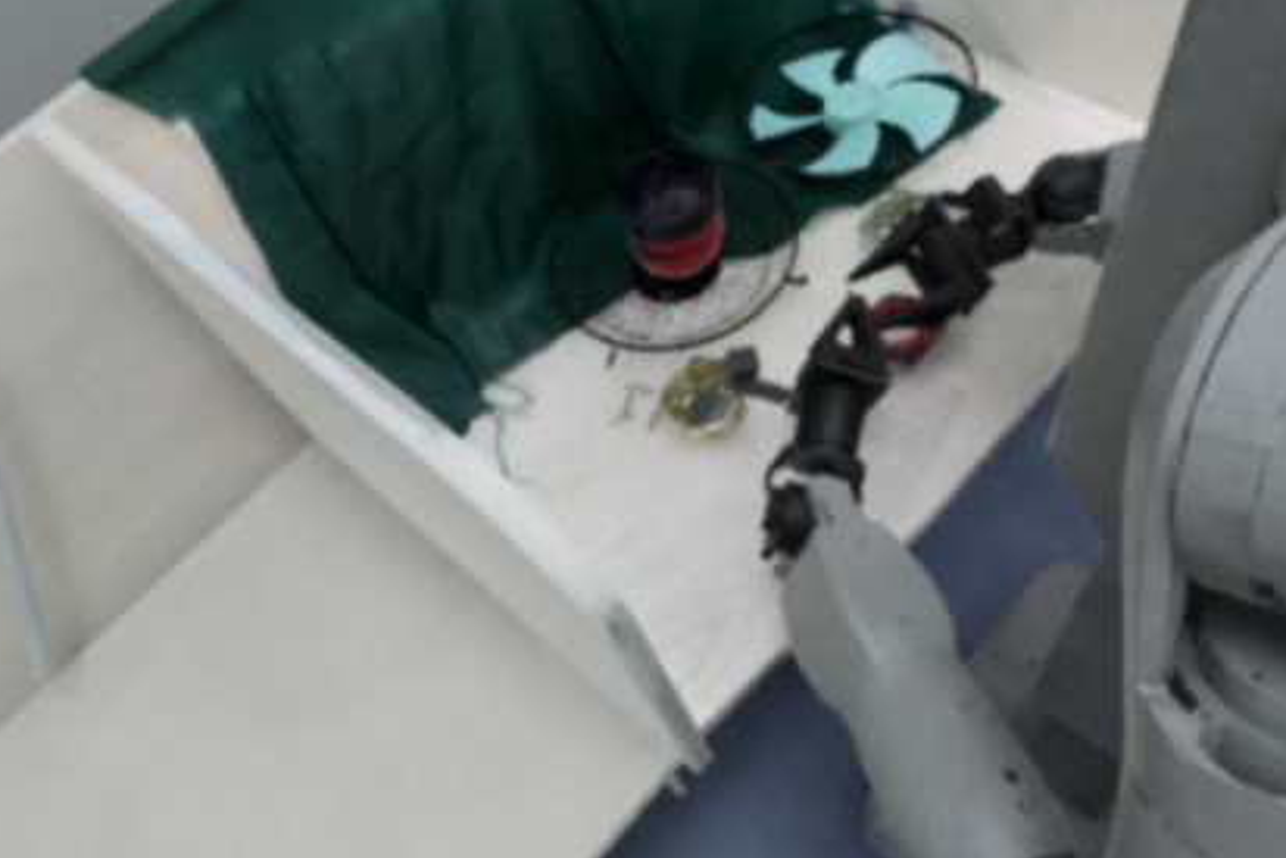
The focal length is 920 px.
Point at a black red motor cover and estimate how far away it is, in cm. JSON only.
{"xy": [688, 223], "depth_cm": 99.4}
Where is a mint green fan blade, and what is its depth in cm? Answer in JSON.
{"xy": [853, 151], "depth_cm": 111.0}
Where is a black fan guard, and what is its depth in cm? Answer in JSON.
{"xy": [669, 291], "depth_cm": 110.6}
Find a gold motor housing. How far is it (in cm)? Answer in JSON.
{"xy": [706, 372], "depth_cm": 102.4}
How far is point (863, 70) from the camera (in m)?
1.170
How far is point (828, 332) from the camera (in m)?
0.805
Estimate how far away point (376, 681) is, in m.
0.942
